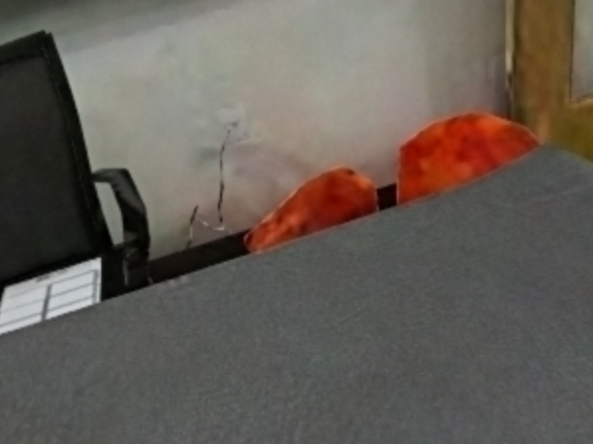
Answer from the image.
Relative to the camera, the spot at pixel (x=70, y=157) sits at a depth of 1.25 meters.
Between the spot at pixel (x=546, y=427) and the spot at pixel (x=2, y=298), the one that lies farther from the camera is the spot at pixel (x=2, y=298).
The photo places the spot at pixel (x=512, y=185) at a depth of 0.73 meters.
